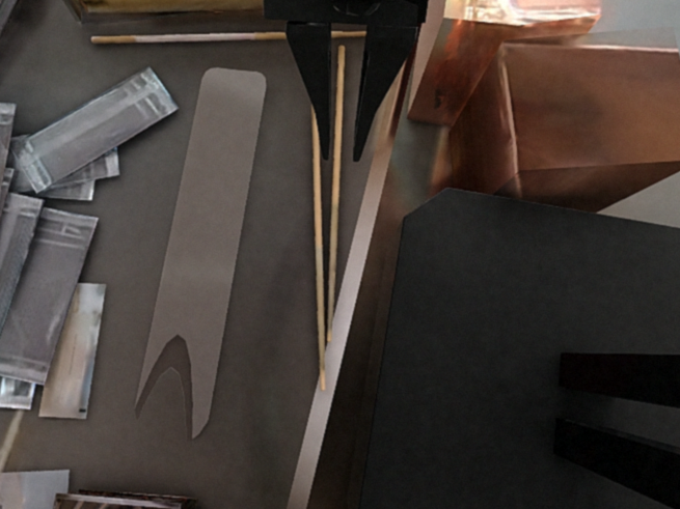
**How far would I have to move to get from the spot at (115, 501) to the brown carton at pixel (604, 88) in a straight line? Use a full sentence.**
From the spot at (115, 501) to the brown carton at pixel (604, 88) it is 81.5 centimetres.

**From where this photo was taken, how far away is the brown carton at pixel (604, 88)? Use a full sentence.**
The depth of the brown carton at pixel (604, 88) is 74.0 centimetres.

**Compare the depth of the spot at (376, 369) and the forked grey-brown strip at pixel (193, 226). Which is farther? Use a full sentence.**
Of the spot at (376, 369) and the forked grey-brown strip at pixel (193, 226), the one with the larger depth is the spot at (376, 369).

**camera to the loose wooden chopstick at pixel (233, 36) distance pls
Use a full sentence.**
The z-distance from the camera to the loose wooden chopstick at pixel (233, 36) is 38.6 centimetres.

